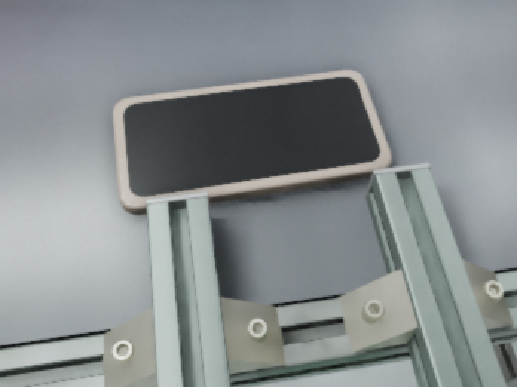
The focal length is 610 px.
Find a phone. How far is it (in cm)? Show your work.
Pixel: (339, 119)
Opposite edges: (116, 159), (378, 117)
Apparent span = √((378 − 116)² + (159 − 117)²) = 265 px
Real span ≈ 14.9 cm
Depth = focal length × real span / apparent span = 610 × 14.9 / 265 = 34.3 cm
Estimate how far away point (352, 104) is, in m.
0.36
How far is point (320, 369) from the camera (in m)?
0.30
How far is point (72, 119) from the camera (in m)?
0.35
